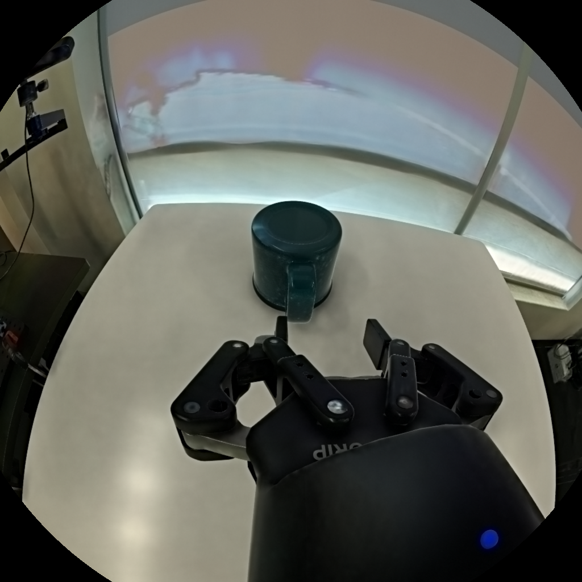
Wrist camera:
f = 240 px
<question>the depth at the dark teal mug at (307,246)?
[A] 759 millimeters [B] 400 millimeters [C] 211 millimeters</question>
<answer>C</answer>
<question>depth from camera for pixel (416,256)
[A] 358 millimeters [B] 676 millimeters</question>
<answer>A</answer>
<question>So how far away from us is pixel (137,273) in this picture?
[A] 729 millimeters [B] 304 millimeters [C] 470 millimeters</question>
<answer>B</answer>
